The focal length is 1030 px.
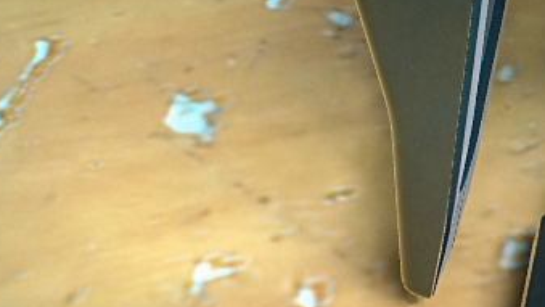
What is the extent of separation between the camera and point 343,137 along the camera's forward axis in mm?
170

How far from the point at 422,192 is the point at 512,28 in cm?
7.2

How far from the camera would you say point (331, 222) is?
15.9 cm

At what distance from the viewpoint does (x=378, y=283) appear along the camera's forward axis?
0.496ft

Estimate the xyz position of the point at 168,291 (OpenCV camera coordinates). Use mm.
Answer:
(-15, 20, 150)

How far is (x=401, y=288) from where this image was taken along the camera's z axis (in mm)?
151

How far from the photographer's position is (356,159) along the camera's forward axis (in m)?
0.167

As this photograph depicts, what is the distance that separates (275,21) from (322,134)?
2.9cm

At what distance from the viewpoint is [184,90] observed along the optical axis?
0.583 feet

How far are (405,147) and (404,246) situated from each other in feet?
0.063

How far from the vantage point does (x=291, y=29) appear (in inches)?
7.40

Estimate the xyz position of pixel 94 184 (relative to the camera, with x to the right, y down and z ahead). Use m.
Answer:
(-0.028, 0.005, 0.164)

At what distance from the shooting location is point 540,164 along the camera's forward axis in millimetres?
166

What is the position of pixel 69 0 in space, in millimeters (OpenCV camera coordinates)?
(-38, -28, 193)

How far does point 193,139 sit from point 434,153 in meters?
0.058

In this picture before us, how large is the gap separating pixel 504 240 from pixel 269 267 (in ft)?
0.118

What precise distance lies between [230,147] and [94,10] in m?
0.043

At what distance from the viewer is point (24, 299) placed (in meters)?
0.149
